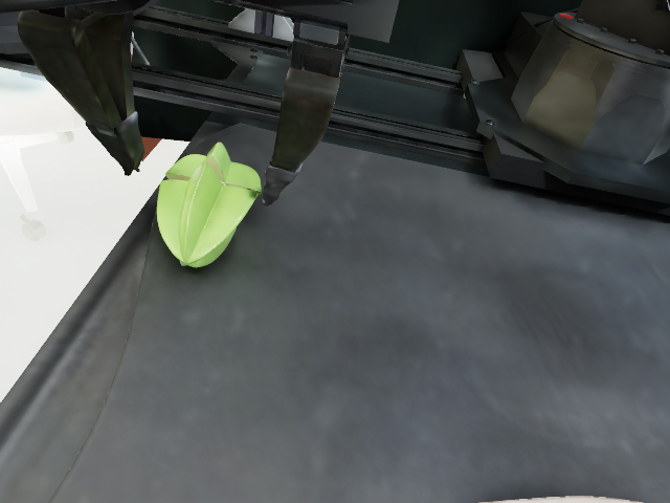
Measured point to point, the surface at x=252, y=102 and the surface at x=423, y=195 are 16 centimeters apart.
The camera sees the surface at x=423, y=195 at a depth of 35 centimeters.
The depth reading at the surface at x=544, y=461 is 20 centimeters.
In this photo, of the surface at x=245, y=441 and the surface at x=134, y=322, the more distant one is the surface at x=134, y=322.
